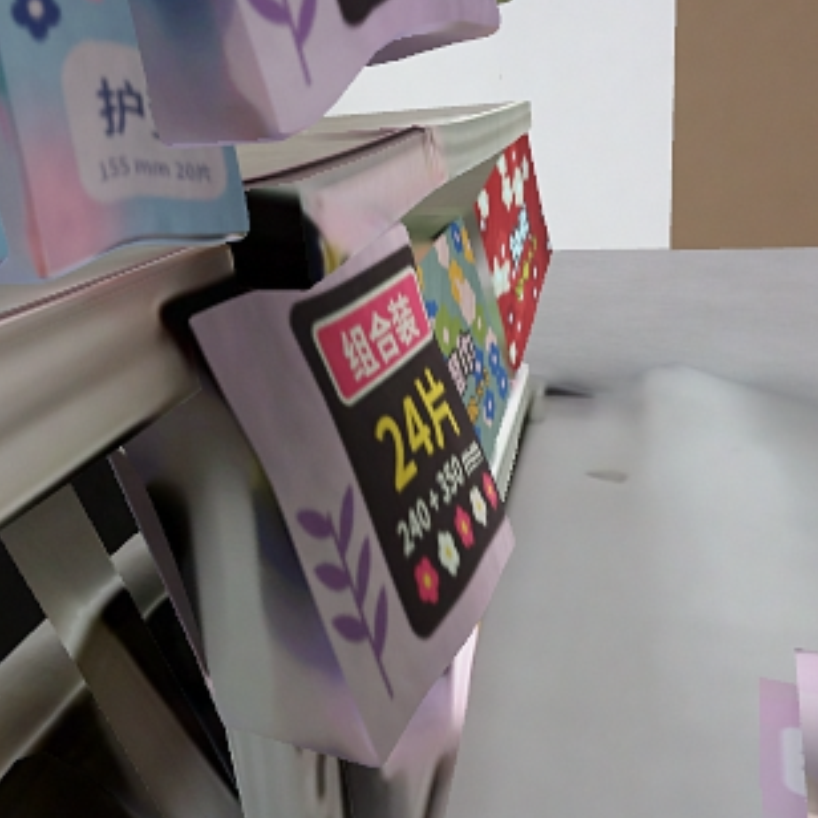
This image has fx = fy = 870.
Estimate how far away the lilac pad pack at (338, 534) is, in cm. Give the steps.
True size ~ 19.0 cm
Endpoints: (234, 289), (414, 714)
Apparent size = sqrt((414 - 234)**2 + (714 - 289)**2) = 462 px
Distance from the camera = focal length * true size / apparent size = 870 * 19.0 / 462 = 35.8 cm
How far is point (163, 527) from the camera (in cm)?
37.6
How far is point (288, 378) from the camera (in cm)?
34.8
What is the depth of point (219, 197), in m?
0.321
